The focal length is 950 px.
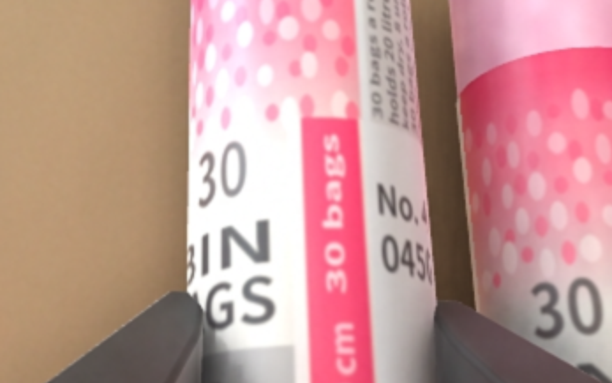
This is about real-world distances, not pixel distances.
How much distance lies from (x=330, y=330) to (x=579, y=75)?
0.157 ft

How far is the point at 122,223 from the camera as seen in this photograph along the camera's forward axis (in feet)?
0.442

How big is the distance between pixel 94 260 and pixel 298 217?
47mm

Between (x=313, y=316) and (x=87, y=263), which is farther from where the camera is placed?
(x=87, y=263)

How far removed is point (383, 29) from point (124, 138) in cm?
4.8

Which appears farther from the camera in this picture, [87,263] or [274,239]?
[87,263]

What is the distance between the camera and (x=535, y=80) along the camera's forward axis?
0.119 metres

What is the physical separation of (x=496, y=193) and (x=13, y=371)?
0.068 meters

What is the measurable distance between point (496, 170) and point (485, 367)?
39 millimetres

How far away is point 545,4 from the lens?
12.2 cm

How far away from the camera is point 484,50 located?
0.126 meters

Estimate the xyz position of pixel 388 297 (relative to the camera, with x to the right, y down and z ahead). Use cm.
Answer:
(0.8, 1.1, 9.7)

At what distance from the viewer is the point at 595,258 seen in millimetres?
110

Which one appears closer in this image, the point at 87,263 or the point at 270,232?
the point at 270,232

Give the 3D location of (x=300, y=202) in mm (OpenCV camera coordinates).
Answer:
(-1, 1, 98)

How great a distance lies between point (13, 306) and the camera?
0.427 feet

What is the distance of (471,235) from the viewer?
12.5 centimetres

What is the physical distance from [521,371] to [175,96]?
0.074 metres

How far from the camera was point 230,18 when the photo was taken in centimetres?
10.8

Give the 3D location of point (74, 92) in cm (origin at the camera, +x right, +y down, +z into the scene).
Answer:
(-3.5, -1.5, 14.1)

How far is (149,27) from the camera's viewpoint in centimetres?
14.5
